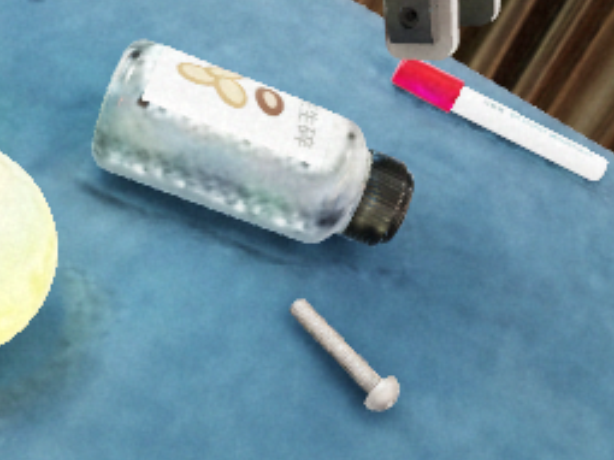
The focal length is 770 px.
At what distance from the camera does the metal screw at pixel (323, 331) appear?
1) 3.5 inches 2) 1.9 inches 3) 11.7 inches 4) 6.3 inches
3)
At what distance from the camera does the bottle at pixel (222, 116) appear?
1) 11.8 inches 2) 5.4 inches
1)
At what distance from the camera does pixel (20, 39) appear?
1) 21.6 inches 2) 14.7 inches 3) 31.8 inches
2)
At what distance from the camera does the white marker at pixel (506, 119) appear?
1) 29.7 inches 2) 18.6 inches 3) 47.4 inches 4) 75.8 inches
2)
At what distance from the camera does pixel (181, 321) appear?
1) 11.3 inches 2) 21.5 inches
1)
